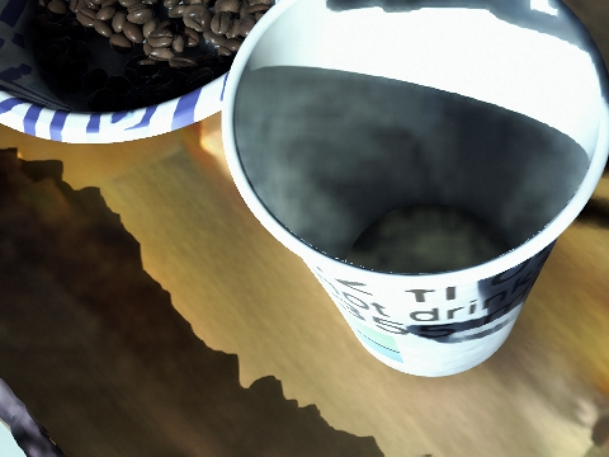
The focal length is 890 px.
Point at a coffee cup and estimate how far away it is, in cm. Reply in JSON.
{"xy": [433, 201], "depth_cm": 30.6}
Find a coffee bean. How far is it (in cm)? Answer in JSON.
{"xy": [100, 23], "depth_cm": 34.8}
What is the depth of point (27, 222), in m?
0.323
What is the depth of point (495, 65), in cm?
24.0
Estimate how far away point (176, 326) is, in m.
0.301
